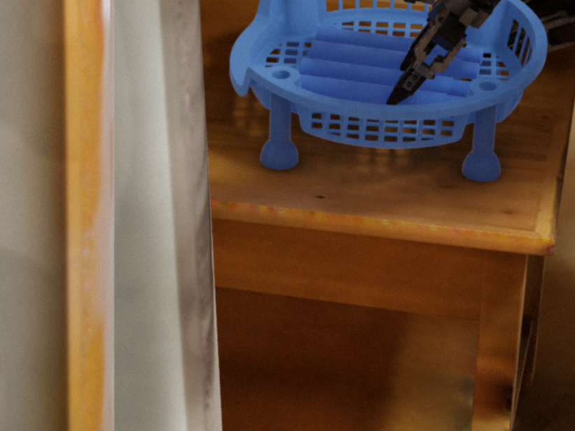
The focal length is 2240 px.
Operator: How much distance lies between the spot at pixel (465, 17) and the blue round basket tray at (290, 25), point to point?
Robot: roughly 0.28 metres
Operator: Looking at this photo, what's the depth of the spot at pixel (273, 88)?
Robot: The camera is 2.28 metres from the spot at pixel (273, 88).
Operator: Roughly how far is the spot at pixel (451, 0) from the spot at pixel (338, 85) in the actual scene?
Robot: That's roughly 0.17 metres.
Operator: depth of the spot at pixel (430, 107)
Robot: It's 2.25 metres away.
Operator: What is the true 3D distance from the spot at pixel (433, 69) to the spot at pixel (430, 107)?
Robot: It comes to 0.05 metres.
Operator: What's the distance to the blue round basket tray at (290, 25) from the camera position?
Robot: About 2.48 metres from the camera.
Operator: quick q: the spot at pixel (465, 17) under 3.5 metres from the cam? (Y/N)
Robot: Y
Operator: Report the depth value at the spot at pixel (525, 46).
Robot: About 2.42 metres from the camera.
